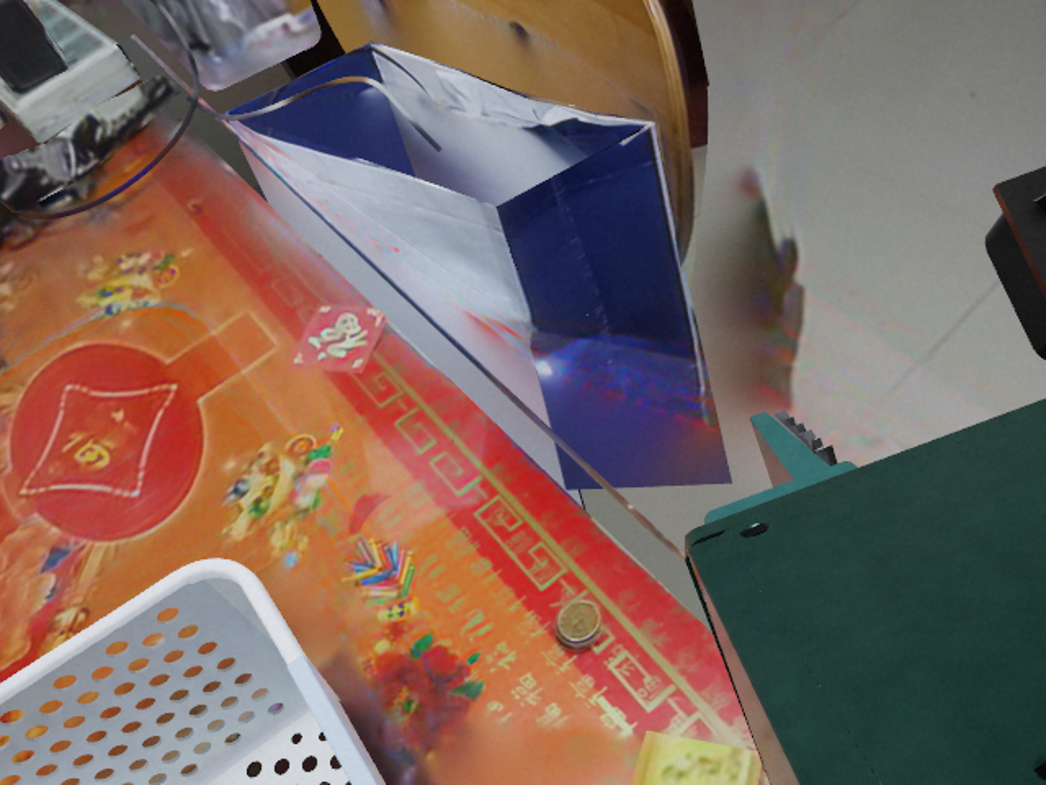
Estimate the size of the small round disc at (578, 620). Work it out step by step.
True size: about 2.4 cm
Edges: (578, 601), (578, 650)
Size in the image = 650 - 601 = 49 px
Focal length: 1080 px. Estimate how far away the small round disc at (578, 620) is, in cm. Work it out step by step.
Depth = focal length * true size / size in the image = 1080 * 2.4 / 49 = 52.9 cm
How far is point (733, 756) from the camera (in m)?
0.474
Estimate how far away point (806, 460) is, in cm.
20.8
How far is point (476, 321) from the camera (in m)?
0.817
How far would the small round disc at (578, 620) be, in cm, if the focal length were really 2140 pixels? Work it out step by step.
Depth = focal length * true size / size in the image = 2140 * 2.4 / 49 = 104.8 cm
